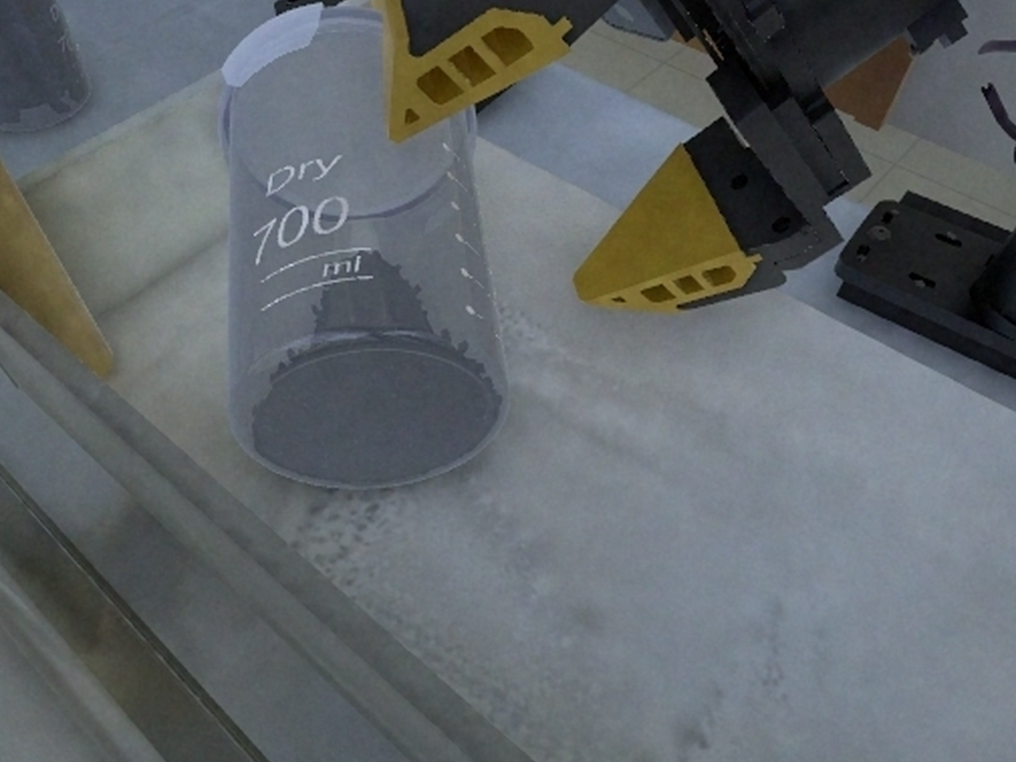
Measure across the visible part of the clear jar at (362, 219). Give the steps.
Physical size ~ 16.4 cm
Endpoints: (355, 6), (371, 487)
Size in pixels = sqrt((371 - 355)**2 + (487 - 6)**2) = 481 px
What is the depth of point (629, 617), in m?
0.249
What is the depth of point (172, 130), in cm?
30.4
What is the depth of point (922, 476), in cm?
27.5
